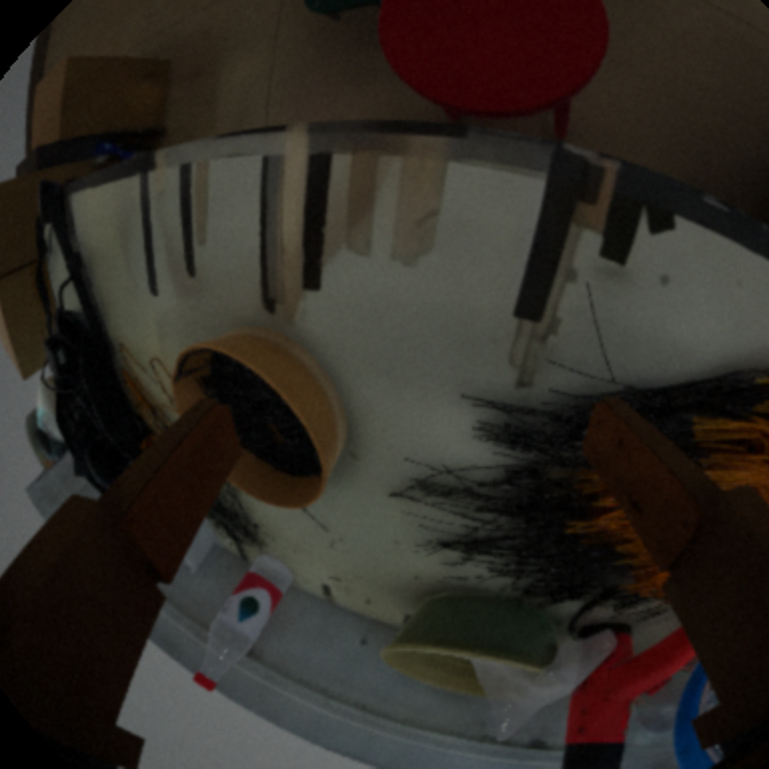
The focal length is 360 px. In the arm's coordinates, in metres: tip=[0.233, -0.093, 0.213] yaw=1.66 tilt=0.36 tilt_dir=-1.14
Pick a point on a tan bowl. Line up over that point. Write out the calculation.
Tan bowl: pixel (297, 375)
Where the gripper would land: (490, 276)
Gap right in the picture ~ -0.106 m
Gap up in the picture ~ -0.065 m
Picture right, in the arm's axes = (cos(yaw), sin(yaw)) = (cos(1.66), sin(1.66)) = (-0.089, 0.996)
Picture up, in the arm's axes = (-sin(yaw), cos(yaw)) = (-0.996, -0.089)
Move = gap right * picture right + gap up * picture up = -0.106 * (-0.089, 0.996) + (-0.065) * (-0.996, -0.089) = (0.074, -0.100) m
New position = tip + move = (0.233, -0.093) + (0.074, -0.100) = (0.307, -0.193) m
Distance to move = sqrt(0.074**2 + (-0.100)**2) = 0.124 m
Already lined up (within 0.02 m)? 0.124 >= 0.02, so no
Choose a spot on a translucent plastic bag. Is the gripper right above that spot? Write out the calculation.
Translucent plastic bag: pixel (541, 687)
Where the gripper would land: (490, 276)
Gap right in the picture ~ 0.120 m
Gap up in the picture ~ -0.320 m
Picture right, in the arm's axes = (cos(yaw), sin(yaw)) = (cos(1.66), sin(1.66)) = (-0.089, 0.996)
Picture up, in the arm's axes = (-sin(yaw), cos(yaw)) = (-0.996, -0.089)
Move = gap right * picture right + gap up * picture up = 0.120 * (-0.089, 0.996) + (-0.320) * (-0.996, -0.089) = (0.308, 0.148) m
New position = tip + move = (0.233, -0.093) + (0.308, 0.148) = (0.541, 0.055) m
Distance to move = sqrt(0.308**2 + 0.148**2) = 0.342 m
Lined up (within 0.02 m)? 0.342 >= 0.02, so no
